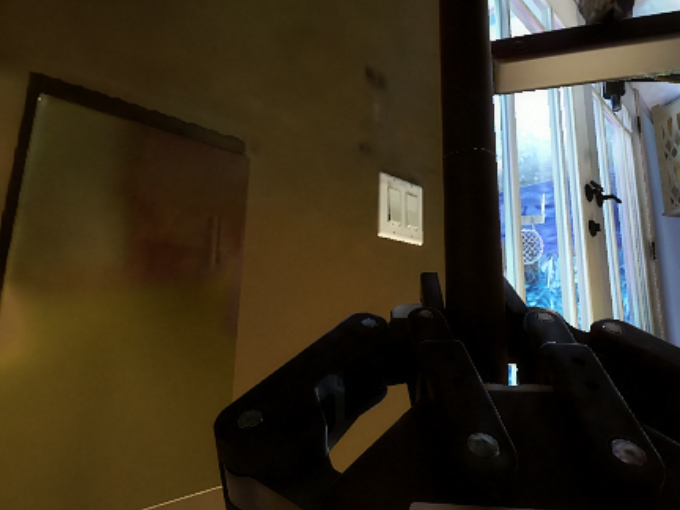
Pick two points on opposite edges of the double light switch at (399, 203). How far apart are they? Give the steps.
Real span ≈ 11.5 cm
Edges: (399, 178), (399, 240)
Span in the image = 240 - 178 = 62 px
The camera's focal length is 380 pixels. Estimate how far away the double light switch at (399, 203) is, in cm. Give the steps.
Depth = focal length × real span / span in the image = 380 × 11.5 / 62 = 70.5 cm
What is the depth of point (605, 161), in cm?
171.2
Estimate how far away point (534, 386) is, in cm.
9.6
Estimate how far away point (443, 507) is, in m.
0.06
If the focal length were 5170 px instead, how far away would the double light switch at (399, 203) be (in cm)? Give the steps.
Depth = focal length × real span / span in the image = 5170 × 11.5 / 62 = 959.0 cm
